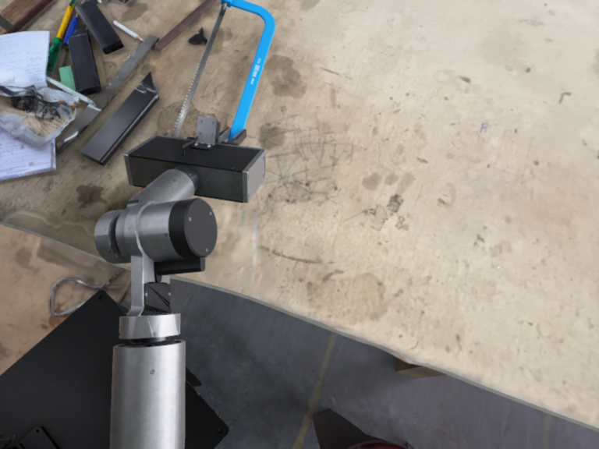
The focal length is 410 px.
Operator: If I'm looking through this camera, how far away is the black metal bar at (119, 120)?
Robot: 696 millimetres
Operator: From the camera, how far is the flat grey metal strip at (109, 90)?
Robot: 734 millimetres
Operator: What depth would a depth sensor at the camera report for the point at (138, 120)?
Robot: 704 millimetres
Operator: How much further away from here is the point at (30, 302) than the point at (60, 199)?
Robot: 734 millimetres
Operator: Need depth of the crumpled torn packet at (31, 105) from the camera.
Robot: 688 millimetres
